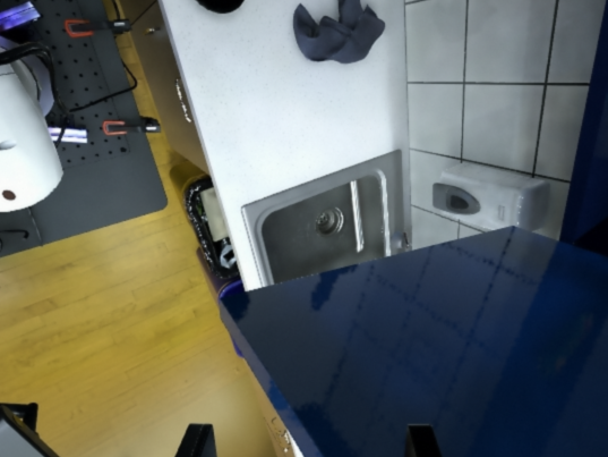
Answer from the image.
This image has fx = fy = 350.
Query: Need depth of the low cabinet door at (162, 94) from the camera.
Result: approximately 119.9 cm
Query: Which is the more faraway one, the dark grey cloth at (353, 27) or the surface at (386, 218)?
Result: the surface at (386, 218)
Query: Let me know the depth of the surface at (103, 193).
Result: approximately 80.5 cm
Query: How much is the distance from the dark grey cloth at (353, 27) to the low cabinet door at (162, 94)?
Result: approximately 69.4 cm
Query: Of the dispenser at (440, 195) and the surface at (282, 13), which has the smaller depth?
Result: the surface at (282, 13)
